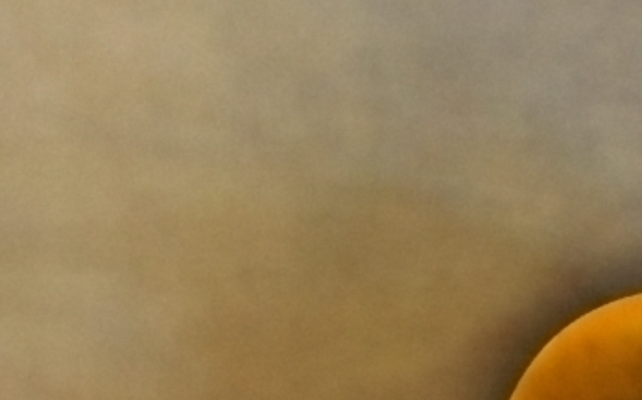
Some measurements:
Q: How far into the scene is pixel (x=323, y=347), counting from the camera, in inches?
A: Maybe 7.7in.
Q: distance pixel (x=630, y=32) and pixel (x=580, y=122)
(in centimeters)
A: 1.4cm
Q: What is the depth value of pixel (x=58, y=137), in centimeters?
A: The camera is 18.0cm from pixel (x=58, y=137).
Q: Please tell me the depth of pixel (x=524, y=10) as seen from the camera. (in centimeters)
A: Roughly 16.8cm.
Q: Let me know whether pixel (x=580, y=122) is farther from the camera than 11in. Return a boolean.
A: false
